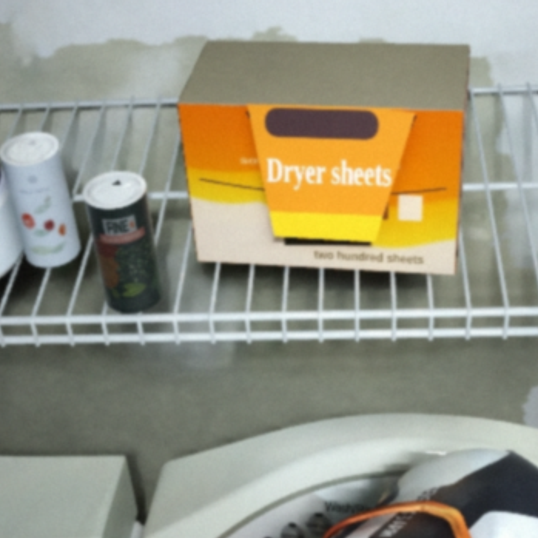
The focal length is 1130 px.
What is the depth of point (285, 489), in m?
0.89
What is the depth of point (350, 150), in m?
0.73
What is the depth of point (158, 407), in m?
1.30
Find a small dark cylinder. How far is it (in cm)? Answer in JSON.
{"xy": [124, 282], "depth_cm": 76.8}
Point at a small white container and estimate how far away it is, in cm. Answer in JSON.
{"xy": [33, 191], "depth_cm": 79.1}
